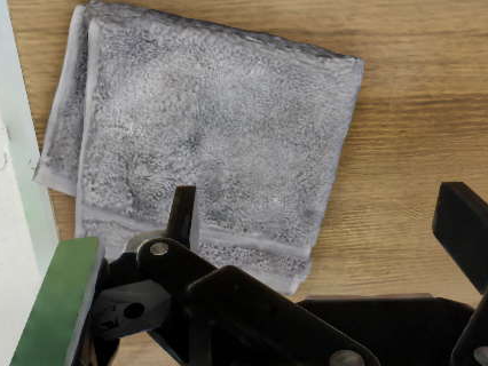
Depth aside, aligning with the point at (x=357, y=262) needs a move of 0.073 meters to the right and 0.132 meters down.
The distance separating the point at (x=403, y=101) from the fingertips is 0.171 meters.
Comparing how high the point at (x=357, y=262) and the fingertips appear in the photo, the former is lower.
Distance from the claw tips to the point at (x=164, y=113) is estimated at 0.130 meters.
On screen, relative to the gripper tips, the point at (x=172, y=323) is lower.
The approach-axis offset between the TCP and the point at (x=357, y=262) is 0.139 meters.
